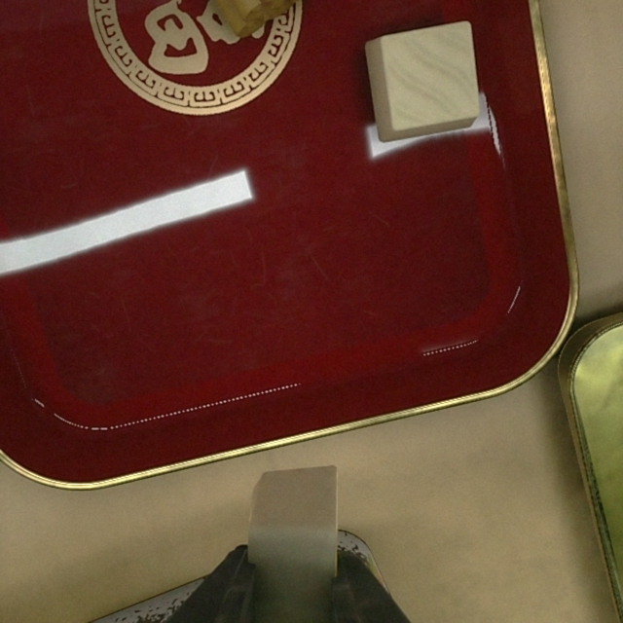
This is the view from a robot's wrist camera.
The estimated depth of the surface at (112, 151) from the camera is 17 cm.
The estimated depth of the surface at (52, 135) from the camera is 17 cm.
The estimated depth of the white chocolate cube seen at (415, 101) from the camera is 16 cm.
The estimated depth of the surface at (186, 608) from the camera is 8 cm.
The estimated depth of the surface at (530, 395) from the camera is 19 cm.
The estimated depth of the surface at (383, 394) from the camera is 18 cm.
